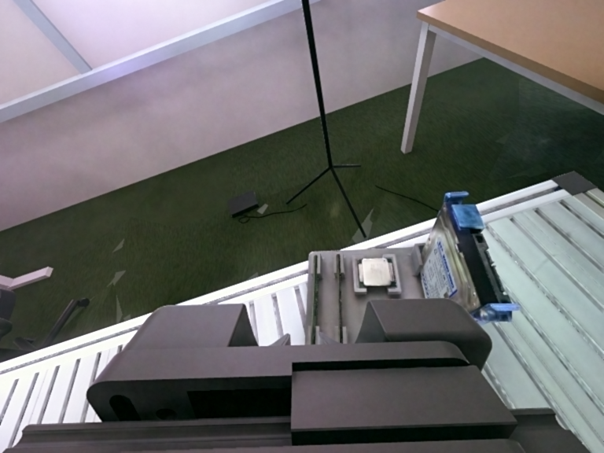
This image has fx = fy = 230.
[INFO] distance from camera to the surface at <289, 233> (centimetres): 145.6
[INFO] line length the dark grey rectangular slab seen at <246, 200> to the silver processor seen at <367, 270> (centimetres): 141.1
[INFO] depth at the silver processor seen at <367, 270> (centimetres): 34.7
[INFO] sensor-to-dark grey rectangular slab seen at <246, 200> distance (centimetres): 164.3
[INFO] camera depth of the hard drive seen at <471, 288> (centimetres): 18.9
